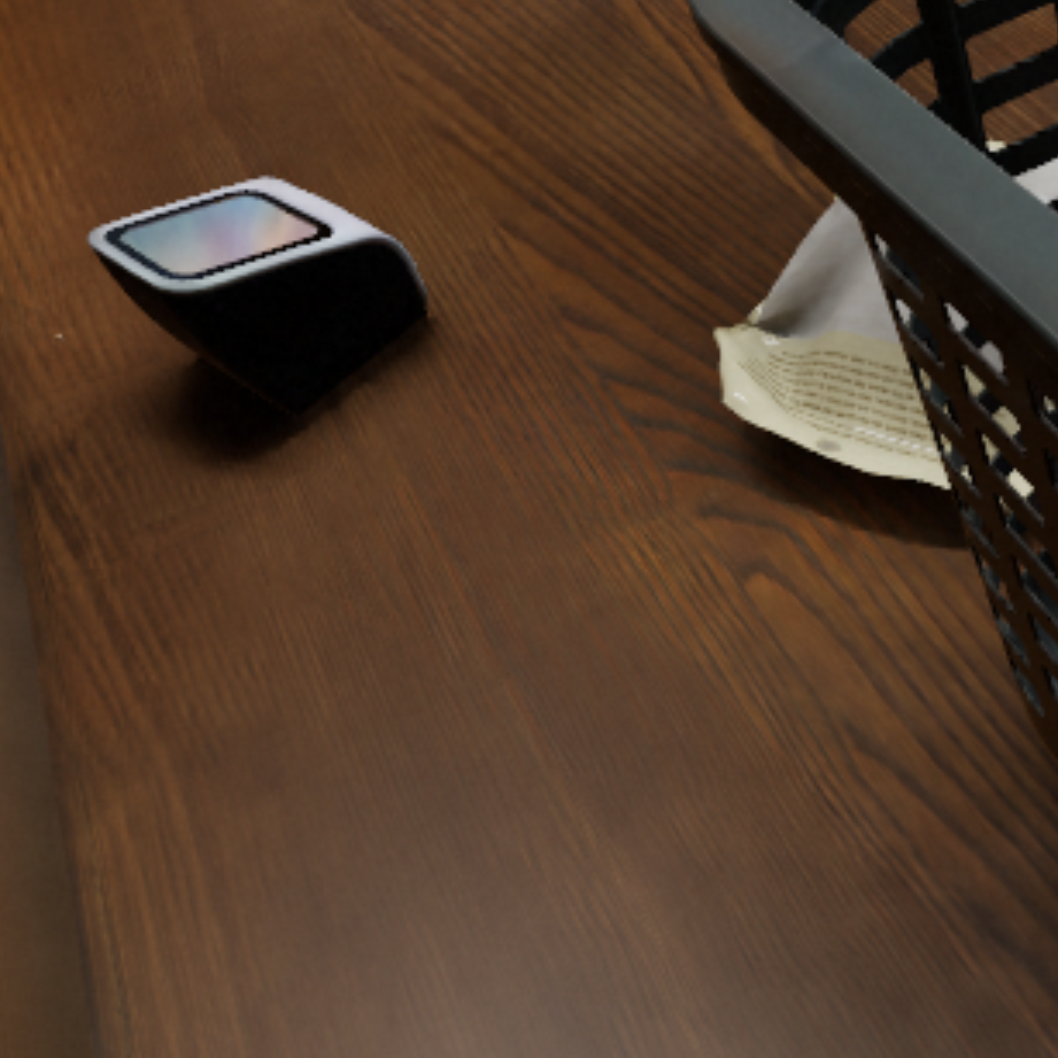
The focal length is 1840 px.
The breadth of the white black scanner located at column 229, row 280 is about 116mm.
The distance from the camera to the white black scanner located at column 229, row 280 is 747mm.
